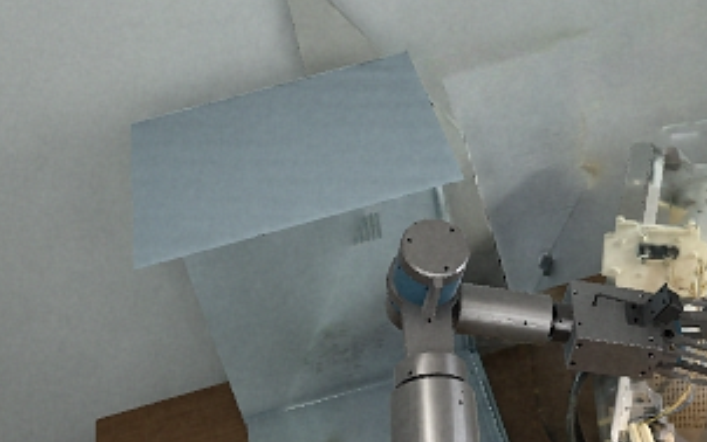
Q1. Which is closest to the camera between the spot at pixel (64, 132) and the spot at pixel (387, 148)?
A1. From the camera's viewpoint, the closer of the spot at pixel (64, 132) and the spot at pixel (387, 148) is the spot at pixel (387, 148).

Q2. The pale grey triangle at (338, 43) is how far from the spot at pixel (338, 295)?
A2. The real-world distance between the spot at pixel (338, 295) and the pale grey triangle at (338, 43) is approximately 0.3 m.

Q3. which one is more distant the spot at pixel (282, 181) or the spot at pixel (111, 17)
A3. Between the spot at pixel (282, 181) and the spot at pixel (111, 17), the more distant from the lens is the spot at pixel (111, 17).

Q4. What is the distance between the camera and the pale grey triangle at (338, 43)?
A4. The range from the camera to the pale grey triangle at (338, 43) is 1.5 m.

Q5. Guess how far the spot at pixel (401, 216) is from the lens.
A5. In camera coordinates, the spot at pixel (401, 216) has a depth of 1.6 m.

